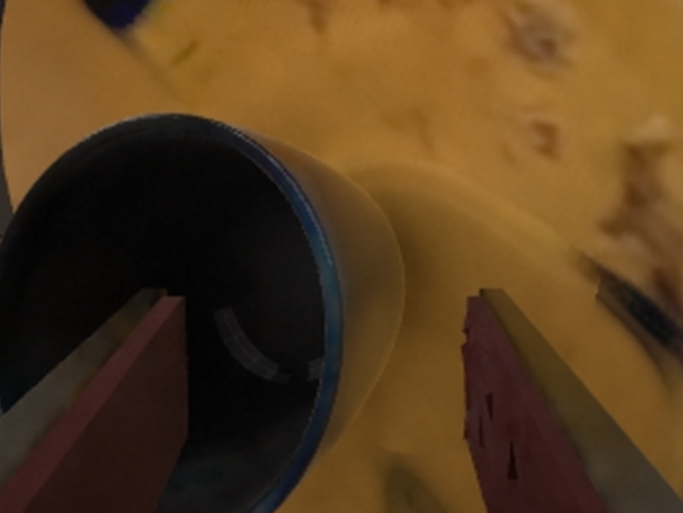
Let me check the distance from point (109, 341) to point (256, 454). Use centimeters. 8.6 centimeters
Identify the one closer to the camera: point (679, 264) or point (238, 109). point (679, 264)
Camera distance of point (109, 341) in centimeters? 6.9 centimeters
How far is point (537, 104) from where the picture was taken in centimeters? 16.3 centimeters
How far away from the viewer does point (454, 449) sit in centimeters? 18.0 centimeters
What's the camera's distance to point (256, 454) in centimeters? 14.8 centimeters
